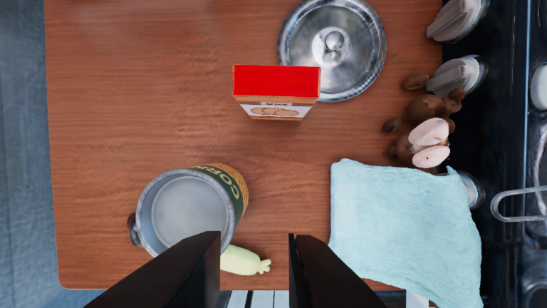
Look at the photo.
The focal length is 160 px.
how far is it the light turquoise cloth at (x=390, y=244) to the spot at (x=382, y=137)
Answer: 0.098 m.
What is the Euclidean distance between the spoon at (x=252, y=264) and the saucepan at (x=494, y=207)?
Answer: 0.163 m.
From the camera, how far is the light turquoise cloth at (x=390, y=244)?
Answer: 0.146 m.
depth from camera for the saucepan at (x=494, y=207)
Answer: 0.078 m.
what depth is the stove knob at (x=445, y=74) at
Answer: 0.134 m.
